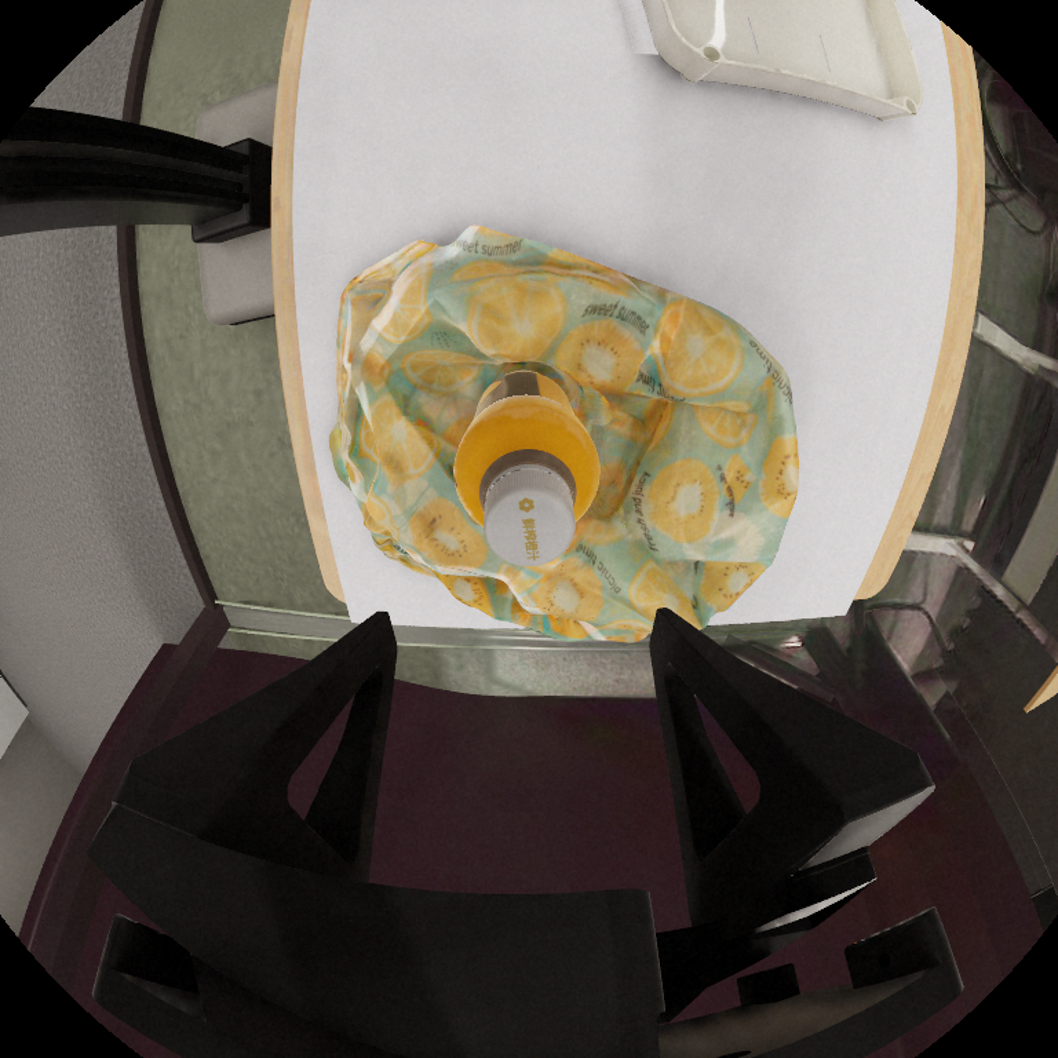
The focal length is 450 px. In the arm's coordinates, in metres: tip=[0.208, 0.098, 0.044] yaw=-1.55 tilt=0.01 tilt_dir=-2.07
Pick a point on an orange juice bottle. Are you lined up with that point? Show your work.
Orange juice bottle: pixel (502, 438)
Where the gripper would land: (521, 545)
Error right in the image ~ -0.006 m
Error up in the image ~ 0.026 m
Image right, in the arm's axes = (cos(yaw), sin(yaw)) = (cos(-1.55), sin(-1.55)) = (0.021, -1.000)
Image up, in the arm's axes = (-sin(yaw), cos(yaw)) = (1.000, 0.021)
Move = error right * image right + error up * image up = -0.006 * (0.021, -1.000) + 0.026 * (1.000, 0.021) = (0.026, 0.007) m
Goal = tip + move = (0.208, 0.098) + (0.026, 0.007) = (0.234, 0.105) m
Distance to move = sqrt(0.026**2 + 0.007**2) = 0.027 m
Lined up (within 0.02 m)? 0.027 >= 0.02, so no
